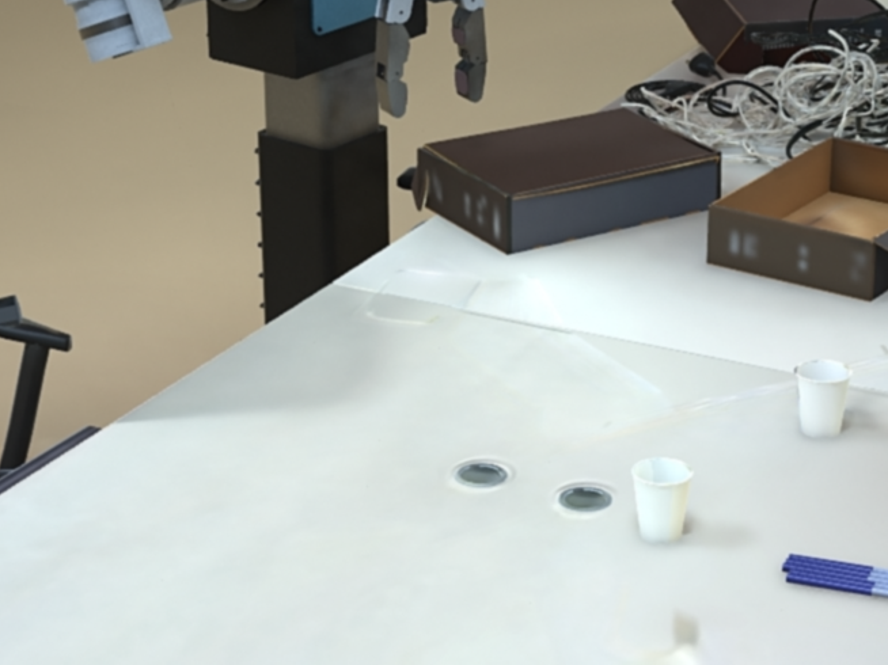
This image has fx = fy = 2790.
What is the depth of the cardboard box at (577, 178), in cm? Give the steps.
True size ≈ 41.7 cm
Edges: (417, 208), (720, 152)
Apparent size = √((720 − 417)² + (208 − 152)²) = 308 px
Distance = focal length × true size ÷ apparent size = 2790 × 41.7 ÷ 308 = 377.7 cm
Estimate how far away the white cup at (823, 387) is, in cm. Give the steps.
True size ≈ 8.9 cm
Edges: (823, 359), (823, 438)
Apparent size = 438 − 359 = 79 px
Distance = focal length × true size ÷ apparent size = 2790 × 8.9 ÷ 79 = 314.3 cm
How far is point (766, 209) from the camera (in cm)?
368.7
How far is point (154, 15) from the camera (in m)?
3.579
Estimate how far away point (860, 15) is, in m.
4.369
